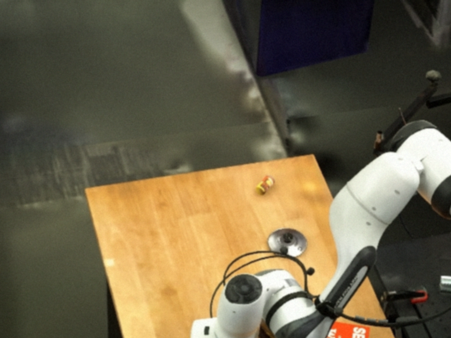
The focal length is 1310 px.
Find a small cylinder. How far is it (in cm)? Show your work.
Position in the image: (263, 189)
Endpoints: (258, 193), (272, 177)
Size in the image = sqrt((272 - 258)^2 + (193 - 177)^2) = 21 px
Physical size: about 5.5 cm
Depth = focal length * physical size / size in the image = 1310 * 5.5 / 21 = 343.1 cm
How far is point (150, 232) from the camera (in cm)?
315.6
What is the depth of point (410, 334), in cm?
297.0
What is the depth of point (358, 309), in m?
3.013
